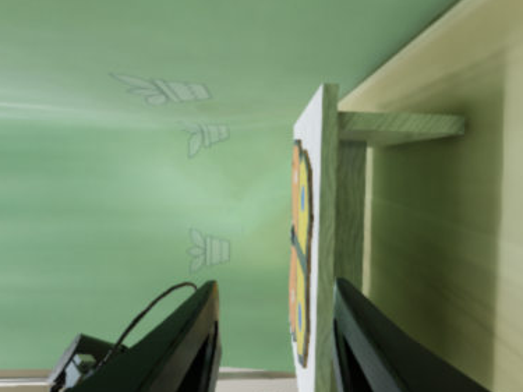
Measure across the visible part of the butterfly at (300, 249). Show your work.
Real size ≈ 16.9 cm
Endpoints: (298, 359), (303, 150)
Apparent size = sqrt((303 - 298)^2 + (359 - 150)^2) = 209 px
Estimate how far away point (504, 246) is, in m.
0.152
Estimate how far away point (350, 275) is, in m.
0.257
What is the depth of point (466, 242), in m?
0.181
